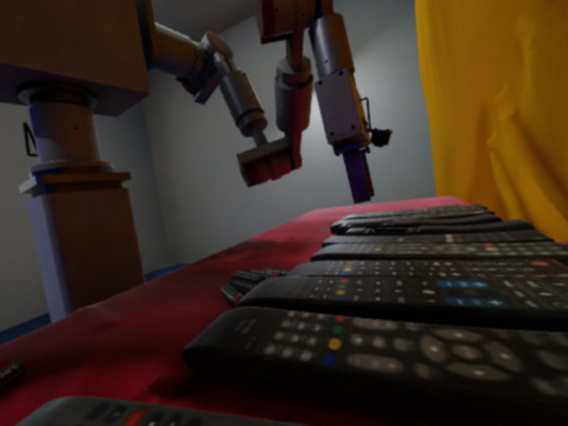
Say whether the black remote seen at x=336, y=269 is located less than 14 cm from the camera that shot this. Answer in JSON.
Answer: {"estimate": false}
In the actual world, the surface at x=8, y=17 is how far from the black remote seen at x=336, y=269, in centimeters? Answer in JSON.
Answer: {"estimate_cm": 57.7}
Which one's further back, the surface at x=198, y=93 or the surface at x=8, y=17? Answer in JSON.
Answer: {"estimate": "surface at x=198, y=93"}
